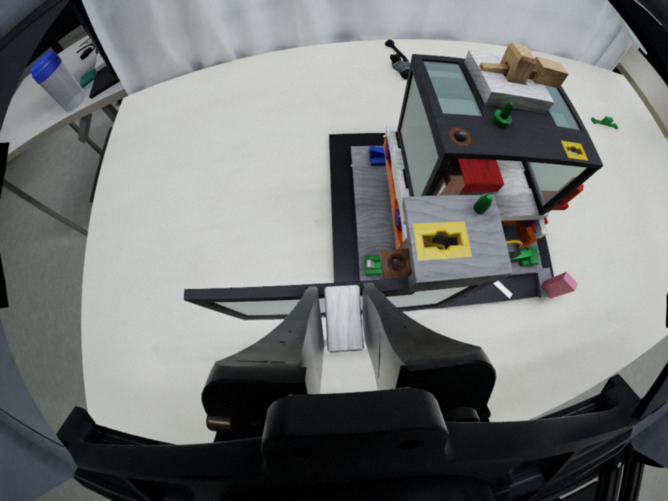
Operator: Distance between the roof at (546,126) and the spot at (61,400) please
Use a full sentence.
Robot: The estimated distance from the spot at (61,400) to the roof at (546,126) is 194.4 cm.
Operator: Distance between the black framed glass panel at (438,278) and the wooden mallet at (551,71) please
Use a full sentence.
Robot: The estimated distance from the wooden mallet at (551,71) to the black framed glass panel at (438,278) is 19.8 cm.
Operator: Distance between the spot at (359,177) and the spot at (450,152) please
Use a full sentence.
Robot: The estimated distance from the spot at (450,152) to the spot at (359,177) is 21.4 cm.
